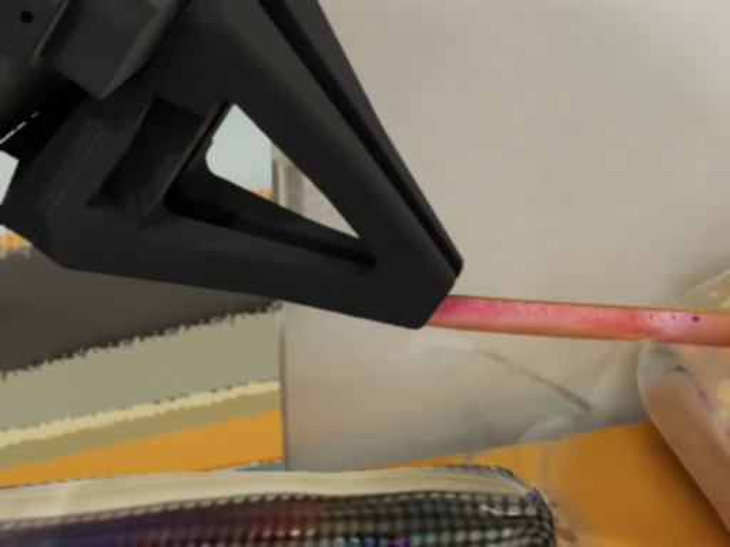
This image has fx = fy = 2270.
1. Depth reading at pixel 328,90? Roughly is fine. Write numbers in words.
forty-six centimetres
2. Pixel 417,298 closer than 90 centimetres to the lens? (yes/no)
yes
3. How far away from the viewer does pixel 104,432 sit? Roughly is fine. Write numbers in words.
seventy-seven centimetres
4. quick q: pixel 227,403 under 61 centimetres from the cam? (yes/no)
no
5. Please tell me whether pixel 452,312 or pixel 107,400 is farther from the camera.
pixel 107,400
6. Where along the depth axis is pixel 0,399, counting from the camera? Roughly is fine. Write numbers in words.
seventy-five centimetres
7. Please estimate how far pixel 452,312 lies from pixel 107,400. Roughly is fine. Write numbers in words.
thirty-two centimetres
